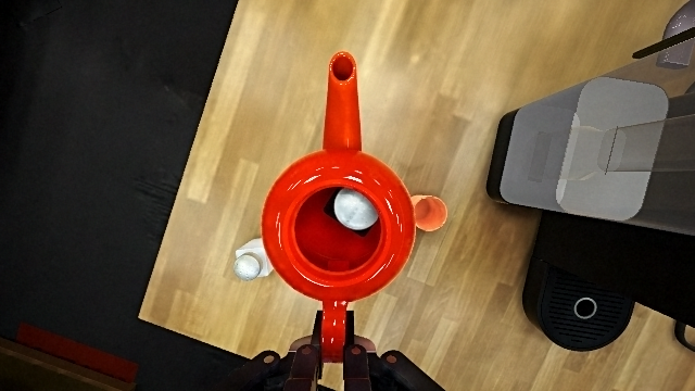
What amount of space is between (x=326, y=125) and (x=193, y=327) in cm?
37.0

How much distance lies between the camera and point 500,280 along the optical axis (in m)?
0.333

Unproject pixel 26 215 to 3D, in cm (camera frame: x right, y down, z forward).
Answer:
(-146.2, 9.2, 109.6)

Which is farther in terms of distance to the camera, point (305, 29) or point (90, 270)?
point (90, 270)

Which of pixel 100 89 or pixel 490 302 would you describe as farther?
pixel 100 89

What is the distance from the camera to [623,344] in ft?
1.111

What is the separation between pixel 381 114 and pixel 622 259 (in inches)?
11.13

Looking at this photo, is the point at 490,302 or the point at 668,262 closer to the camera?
the point at 668,262

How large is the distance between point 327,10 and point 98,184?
135.0cm

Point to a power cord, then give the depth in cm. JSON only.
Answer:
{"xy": [678, 326], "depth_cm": 33.0}

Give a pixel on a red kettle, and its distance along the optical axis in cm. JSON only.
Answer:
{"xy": [343, 276], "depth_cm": 14.5}

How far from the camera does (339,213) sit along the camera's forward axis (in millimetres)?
149

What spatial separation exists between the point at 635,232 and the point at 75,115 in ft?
5.638

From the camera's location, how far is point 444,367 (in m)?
0.345

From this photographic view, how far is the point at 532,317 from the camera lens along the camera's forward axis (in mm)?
318

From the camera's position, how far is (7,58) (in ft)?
3.402

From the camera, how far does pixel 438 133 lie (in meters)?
0.317

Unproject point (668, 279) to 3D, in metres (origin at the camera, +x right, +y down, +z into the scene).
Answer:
(0.253, 0.066, 0.189)

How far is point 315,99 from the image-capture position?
0.316m
